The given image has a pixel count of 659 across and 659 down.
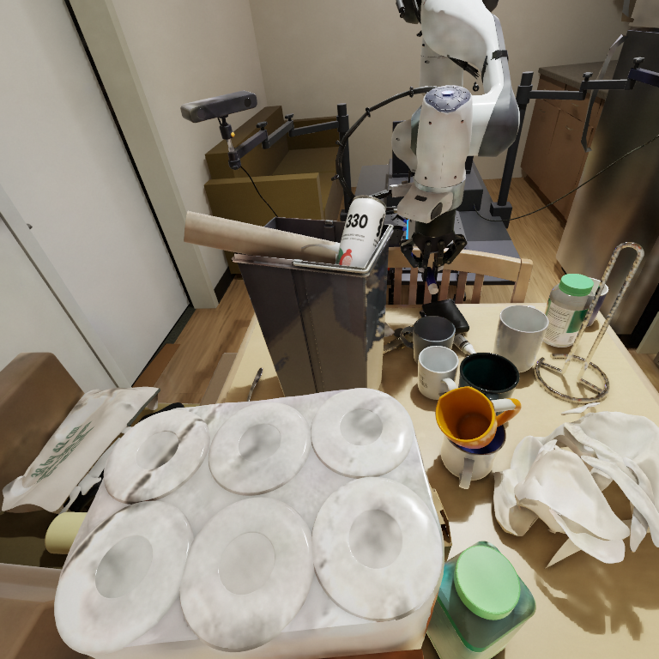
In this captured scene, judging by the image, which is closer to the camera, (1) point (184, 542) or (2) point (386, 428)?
(1) point (184, 542)

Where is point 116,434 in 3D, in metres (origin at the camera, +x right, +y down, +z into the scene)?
(-0.570, 0.281, 1.001)

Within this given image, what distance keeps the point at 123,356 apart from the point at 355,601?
196.5 cm

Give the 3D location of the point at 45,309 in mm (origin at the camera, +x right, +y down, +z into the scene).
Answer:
(-949, -67, 1250)

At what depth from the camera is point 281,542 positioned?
0.31 metres

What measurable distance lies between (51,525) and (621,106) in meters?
2.53

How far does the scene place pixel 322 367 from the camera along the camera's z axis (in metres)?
0.69

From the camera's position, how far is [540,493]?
1.686 feet

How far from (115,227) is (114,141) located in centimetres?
42.1

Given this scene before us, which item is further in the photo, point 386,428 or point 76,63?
point 76,63

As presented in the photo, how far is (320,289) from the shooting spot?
56.1 cm

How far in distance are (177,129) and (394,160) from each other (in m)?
1.25

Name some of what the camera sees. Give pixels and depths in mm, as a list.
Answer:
- grey bin (340, 309): 572 mm
- small white mug (437, 368): 805 mm
- orange mug (462, 424): 640 mm
- white cloth bag (529, 477): 546 mm

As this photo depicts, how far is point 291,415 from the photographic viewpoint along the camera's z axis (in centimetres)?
40.5

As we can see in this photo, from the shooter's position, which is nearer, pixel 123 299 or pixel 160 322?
pixel 123 299

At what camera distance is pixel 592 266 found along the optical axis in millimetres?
1917

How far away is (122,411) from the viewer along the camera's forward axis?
1.05m

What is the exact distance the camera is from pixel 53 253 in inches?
59.58
